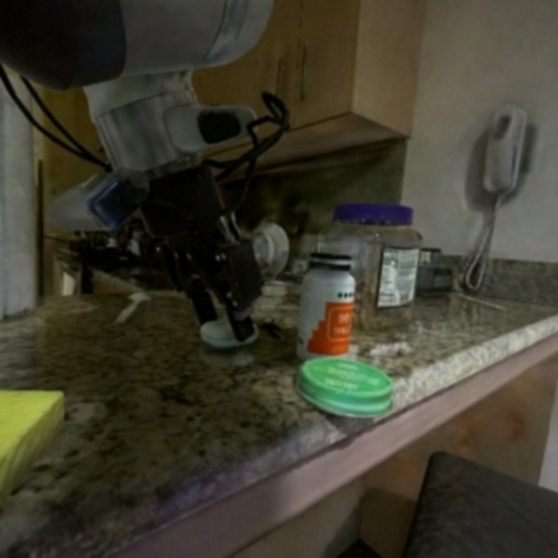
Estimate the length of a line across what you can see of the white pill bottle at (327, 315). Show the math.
Actual span ≈ 4.8 cm
Endpoints: (300, 313), (351, 318)
Span in pixels = √((351 - 300)² + (318 - 313)²) = 51 px
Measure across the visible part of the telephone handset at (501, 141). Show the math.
Actual span ≈ 21.3 cm
Endpoints: (494, 192), (507, 104)
Span in pixels = √((507 - 494)² + (192 - 104)²) = 89 px
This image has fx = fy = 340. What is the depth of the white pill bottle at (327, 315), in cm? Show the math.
Depth = focal length · actual span / span in pixels = 340 · 4.8 / 51 = 32.0 cm
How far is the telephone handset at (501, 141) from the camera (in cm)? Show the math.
Depth = focal length · actual span / span in pixels = 340 · 21.3 / 89 = 81.4 cm
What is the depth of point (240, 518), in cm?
22.4
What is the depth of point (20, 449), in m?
0.151
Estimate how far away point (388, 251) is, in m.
0.447
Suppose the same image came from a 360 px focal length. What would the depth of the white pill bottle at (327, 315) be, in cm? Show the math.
Depth = focal length · actual span / span in pixels = 360 · 4.8 / 51 = 33.9 cm
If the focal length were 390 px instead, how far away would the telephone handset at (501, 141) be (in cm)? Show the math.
Depth = focal length · actual span / span in pixels = 390 · 21.3 / 89 = 93.3 cm
